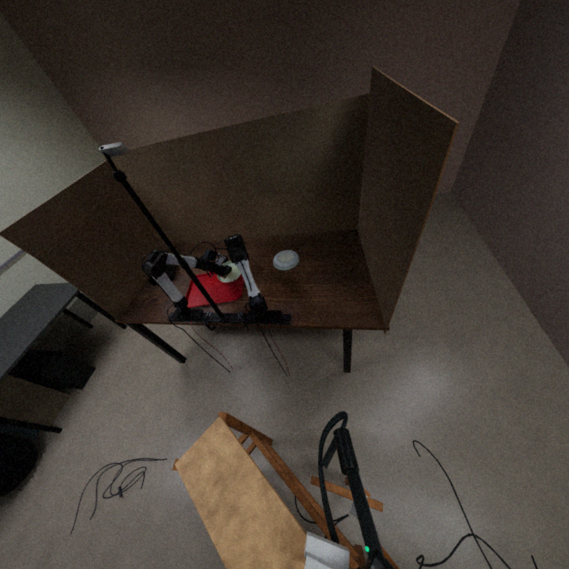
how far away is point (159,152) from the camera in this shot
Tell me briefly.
Somewhere near 1.44 meters.

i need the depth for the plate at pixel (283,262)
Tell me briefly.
Close to 1.53 meters.

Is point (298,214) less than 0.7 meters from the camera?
no

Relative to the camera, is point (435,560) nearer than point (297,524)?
no

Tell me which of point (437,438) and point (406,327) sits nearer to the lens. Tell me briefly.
Point (437,438) is closest.

